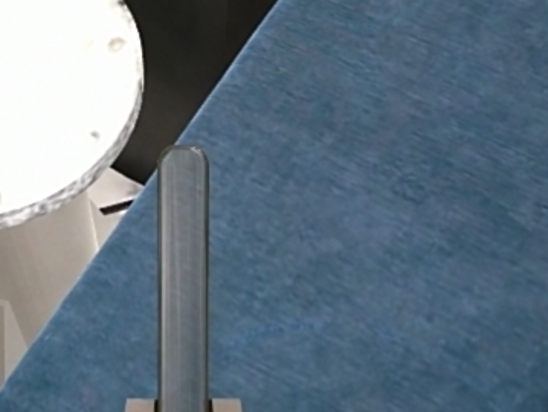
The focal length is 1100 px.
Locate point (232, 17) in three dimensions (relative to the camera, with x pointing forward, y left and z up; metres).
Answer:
(0.836, 0.031, 0.145)

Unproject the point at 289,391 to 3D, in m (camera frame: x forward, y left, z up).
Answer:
(0.380, -0.005, -0.063)

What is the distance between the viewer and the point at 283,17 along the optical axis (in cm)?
45.2

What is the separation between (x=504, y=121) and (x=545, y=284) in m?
0.069

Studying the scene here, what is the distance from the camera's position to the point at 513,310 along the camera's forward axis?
399 millimetres

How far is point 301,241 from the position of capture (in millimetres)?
406

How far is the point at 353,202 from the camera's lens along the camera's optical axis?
0.415m

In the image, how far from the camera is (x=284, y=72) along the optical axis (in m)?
0.439

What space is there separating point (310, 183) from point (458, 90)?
74 mm

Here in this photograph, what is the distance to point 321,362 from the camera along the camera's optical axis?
0.385 metres

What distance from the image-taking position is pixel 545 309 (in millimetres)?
400

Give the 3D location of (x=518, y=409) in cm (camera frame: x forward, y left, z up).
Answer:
(38.2, -8.2, -6.9)

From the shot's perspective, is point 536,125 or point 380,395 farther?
point 536,125

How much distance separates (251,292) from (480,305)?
0.267 feet

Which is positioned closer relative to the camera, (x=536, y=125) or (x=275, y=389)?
(x=275, y=389)

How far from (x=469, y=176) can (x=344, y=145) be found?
4.8 cm

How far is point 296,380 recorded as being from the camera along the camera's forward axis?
1.252 ft

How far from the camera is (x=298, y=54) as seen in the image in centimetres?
44.4

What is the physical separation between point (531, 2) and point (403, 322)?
15.6 centimetres

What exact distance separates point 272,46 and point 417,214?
9.2 centimetres
